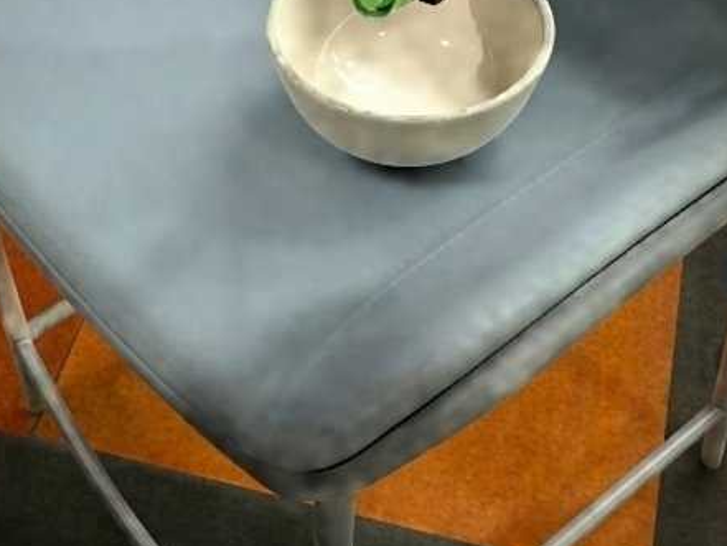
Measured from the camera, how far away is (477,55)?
572 mm

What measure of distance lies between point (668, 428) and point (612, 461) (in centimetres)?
7.0

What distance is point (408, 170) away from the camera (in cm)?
54.6

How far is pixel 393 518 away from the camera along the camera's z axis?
109.5 cm

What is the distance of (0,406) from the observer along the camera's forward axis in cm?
115.2

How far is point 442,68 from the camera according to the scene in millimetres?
578

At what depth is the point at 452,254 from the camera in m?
0.497

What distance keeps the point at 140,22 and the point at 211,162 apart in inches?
4.10

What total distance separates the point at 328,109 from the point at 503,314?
0.118 m

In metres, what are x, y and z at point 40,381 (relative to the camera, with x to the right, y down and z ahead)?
(-0.283, 0.095, 1.004)

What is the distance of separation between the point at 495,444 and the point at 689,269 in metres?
0.306

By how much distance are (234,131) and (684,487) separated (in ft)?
2.378

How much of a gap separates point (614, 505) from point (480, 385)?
0.555 m

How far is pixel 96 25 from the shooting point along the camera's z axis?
0.598 metres

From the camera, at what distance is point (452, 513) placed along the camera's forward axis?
1.098m

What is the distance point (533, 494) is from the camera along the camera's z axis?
111.0 centimetres

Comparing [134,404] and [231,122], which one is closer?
[231,122]

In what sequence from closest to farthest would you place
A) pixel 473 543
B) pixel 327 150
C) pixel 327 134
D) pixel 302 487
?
pixel 302 487 → pixel 327 134 → pixel 327 150 → pixel 473 543

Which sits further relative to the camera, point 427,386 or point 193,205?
point 193,205

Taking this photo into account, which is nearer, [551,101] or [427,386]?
[427,386]

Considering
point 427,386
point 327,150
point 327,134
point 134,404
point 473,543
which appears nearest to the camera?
point 427,386

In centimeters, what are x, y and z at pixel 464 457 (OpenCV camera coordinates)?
(9.8, 18.1, 113.0)

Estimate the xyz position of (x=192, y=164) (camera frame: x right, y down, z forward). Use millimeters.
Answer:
(-82, -52, 548)
